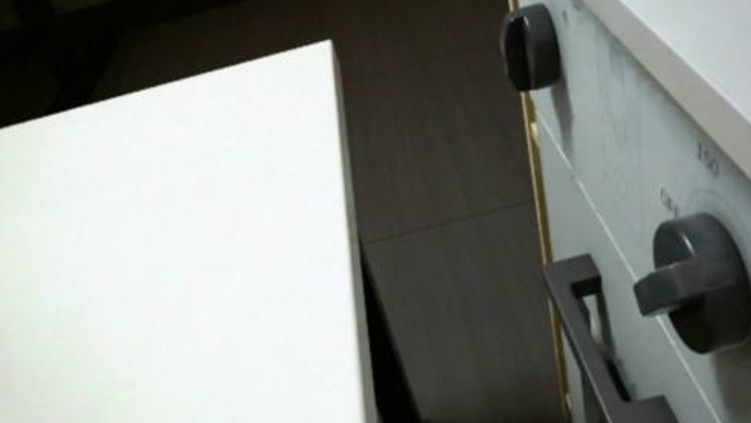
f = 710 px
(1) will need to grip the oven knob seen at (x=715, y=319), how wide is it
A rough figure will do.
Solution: around 3 cm
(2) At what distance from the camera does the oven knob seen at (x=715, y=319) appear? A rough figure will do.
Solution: around 18 cm
